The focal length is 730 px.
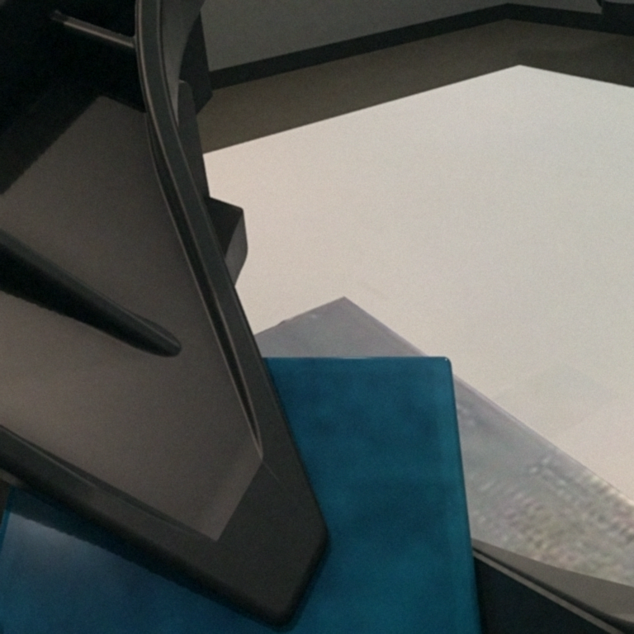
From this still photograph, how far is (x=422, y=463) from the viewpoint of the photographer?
94 mm

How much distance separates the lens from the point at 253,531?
8.6cm

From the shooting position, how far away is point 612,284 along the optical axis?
1.490 feet

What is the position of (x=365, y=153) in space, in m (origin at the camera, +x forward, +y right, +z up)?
(0.692, 0.046, 0.154)

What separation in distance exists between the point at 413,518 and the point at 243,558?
0.84 inches

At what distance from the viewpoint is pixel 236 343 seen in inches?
3.82

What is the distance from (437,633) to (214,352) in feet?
0.14

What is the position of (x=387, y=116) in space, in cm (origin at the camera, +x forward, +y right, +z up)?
(78.5, 7.6, 21.5)

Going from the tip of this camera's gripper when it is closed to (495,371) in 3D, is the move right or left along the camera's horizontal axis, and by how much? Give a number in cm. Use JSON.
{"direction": "right", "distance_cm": 10.6}

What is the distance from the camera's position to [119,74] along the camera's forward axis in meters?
0.12

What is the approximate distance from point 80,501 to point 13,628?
0.02 meters

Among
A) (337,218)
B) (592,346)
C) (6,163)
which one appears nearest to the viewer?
(6,163)

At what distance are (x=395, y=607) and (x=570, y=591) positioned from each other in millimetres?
24

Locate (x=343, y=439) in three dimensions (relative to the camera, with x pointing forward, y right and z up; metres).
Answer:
(0.096, 0.003, -0.016)

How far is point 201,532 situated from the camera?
0.279 ft

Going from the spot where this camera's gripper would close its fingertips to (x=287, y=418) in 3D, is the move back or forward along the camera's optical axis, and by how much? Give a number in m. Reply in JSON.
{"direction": "back", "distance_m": 0.021}

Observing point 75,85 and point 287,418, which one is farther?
point 75,85

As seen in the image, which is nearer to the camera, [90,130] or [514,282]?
[90,130]

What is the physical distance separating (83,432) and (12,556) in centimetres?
1.7

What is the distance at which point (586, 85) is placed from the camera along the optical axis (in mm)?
820

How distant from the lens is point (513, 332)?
41.9cm

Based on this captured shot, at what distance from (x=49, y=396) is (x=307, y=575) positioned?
1.55 inches

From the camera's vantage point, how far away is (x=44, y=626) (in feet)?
0.28

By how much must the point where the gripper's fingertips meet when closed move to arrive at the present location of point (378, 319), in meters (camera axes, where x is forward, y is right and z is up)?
(0.324, 0.048, 0.037)

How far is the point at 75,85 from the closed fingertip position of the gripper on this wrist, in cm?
8.3

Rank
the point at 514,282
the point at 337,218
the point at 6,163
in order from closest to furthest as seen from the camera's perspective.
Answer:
the point at 6,163 < the point at 514,282 < the point at 337,218
